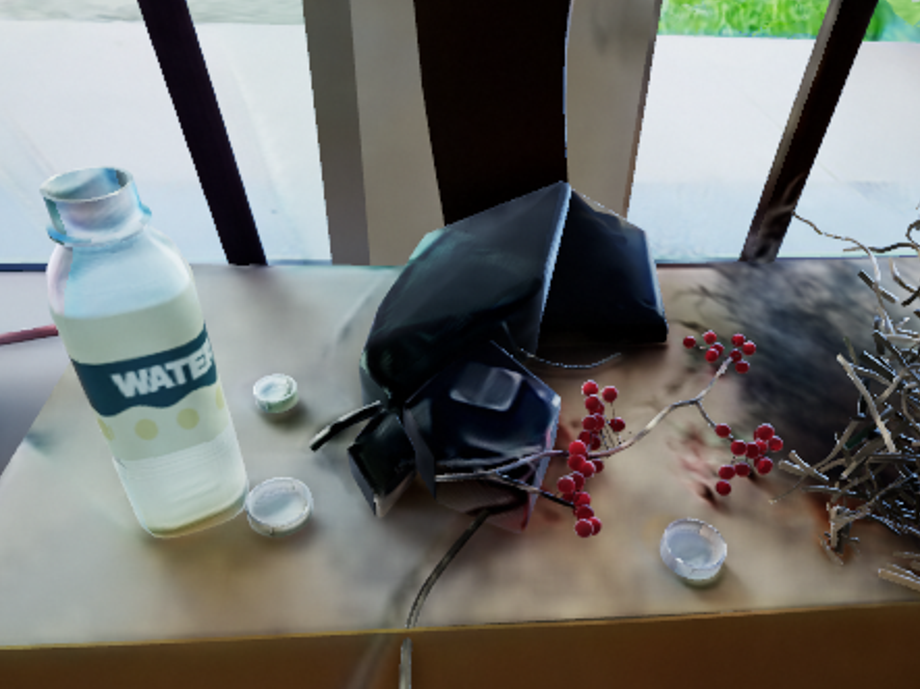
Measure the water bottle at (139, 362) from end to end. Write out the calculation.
Physical size ~ 19.9 cm
Opposite edges: (87, 166), (186, 535)
Apparent size = sqrt((186 - 87)**2 + (535 - 166)**2) = 382 px
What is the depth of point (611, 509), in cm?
45.4
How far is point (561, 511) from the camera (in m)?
0.451
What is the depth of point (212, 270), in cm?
63.5
